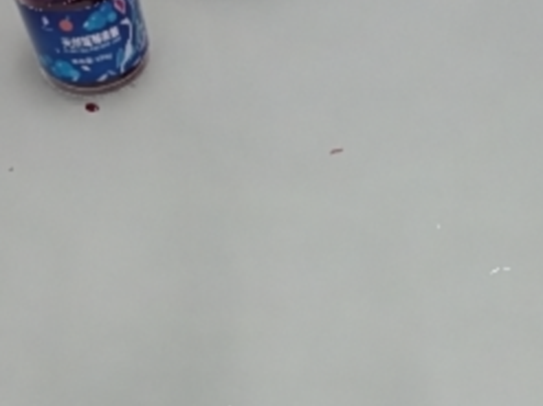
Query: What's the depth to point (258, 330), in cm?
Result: 34.3
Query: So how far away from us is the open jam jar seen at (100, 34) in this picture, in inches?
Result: 16.4
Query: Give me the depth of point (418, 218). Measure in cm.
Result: 37.7
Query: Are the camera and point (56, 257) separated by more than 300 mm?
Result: Yes
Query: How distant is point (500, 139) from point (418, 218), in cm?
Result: 6.6
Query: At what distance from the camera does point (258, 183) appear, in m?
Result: 0.398
